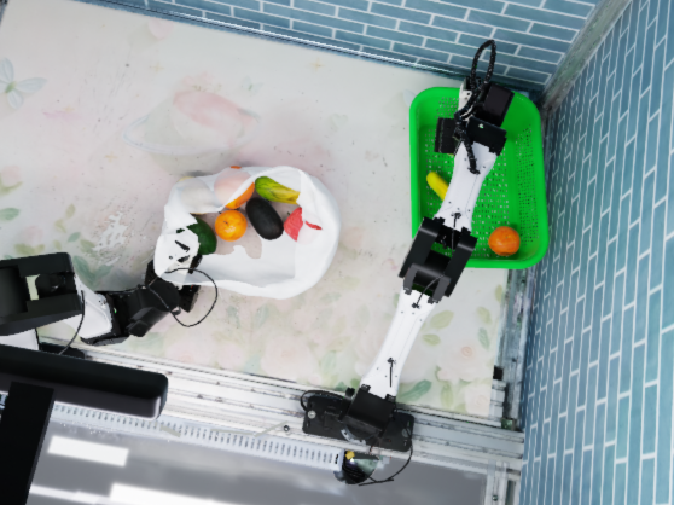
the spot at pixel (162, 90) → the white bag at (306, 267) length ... 1.7 feet
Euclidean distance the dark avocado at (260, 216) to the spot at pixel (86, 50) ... 1.7 feet
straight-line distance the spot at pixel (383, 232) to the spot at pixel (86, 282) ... 1.9 feet
